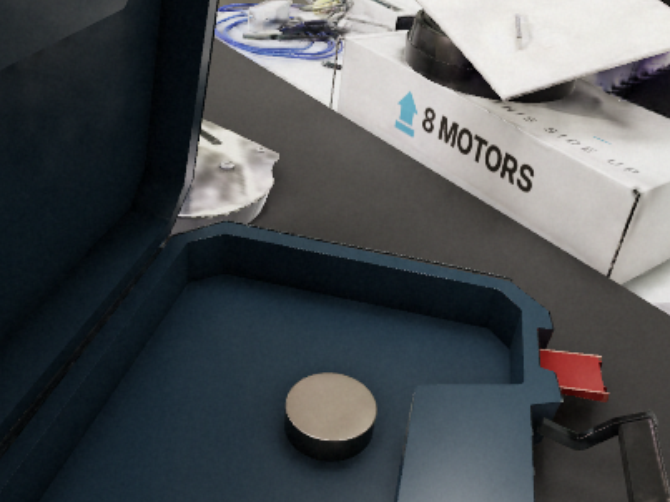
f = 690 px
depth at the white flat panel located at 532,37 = 66.5 cm
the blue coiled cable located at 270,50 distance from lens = 106.7 cm
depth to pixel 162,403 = 42.9 cm
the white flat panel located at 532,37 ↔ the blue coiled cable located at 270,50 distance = 50.8 cm
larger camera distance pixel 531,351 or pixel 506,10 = pixel 506,10
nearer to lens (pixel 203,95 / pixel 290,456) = pixel 290,456
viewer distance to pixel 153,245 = 48.2 cm
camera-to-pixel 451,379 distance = 46.8 cm
